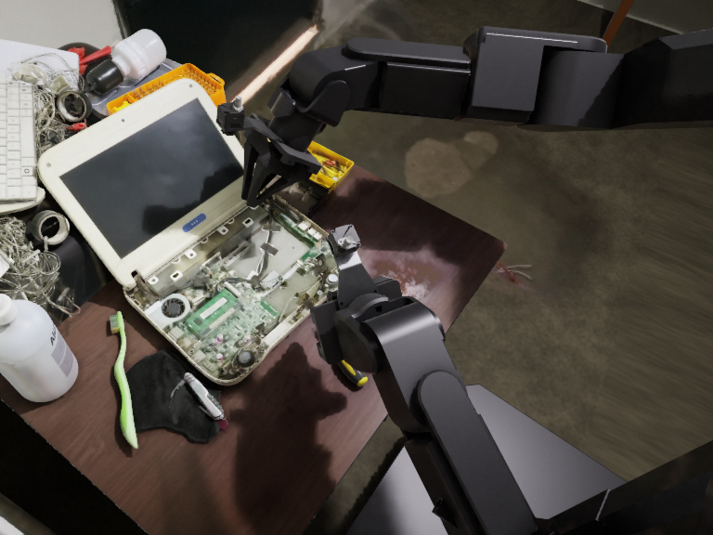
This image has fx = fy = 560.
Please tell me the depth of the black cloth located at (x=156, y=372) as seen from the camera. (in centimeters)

67.0 cm

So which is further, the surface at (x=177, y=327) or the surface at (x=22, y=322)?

the surface at (x=177, y=327)

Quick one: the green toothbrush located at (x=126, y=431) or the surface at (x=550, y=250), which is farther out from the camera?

the surface at (x=550, y=250)

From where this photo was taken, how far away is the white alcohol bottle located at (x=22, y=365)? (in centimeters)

55.9 cm

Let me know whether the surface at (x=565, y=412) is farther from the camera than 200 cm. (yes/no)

no

